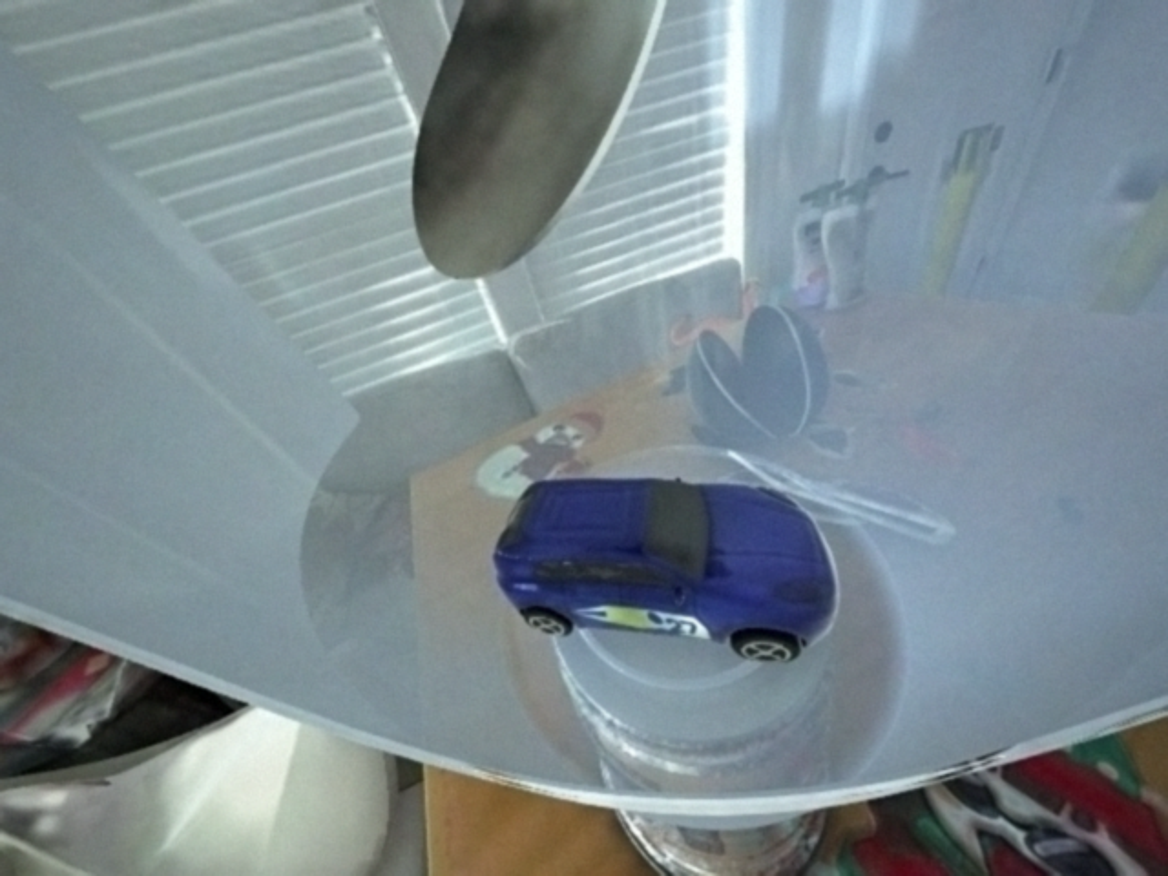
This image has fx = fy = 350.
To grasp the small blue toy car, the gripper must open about 32 mm.
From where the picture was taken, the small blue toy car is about 59 mm away.
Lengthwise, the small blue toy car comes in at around 64 mm.
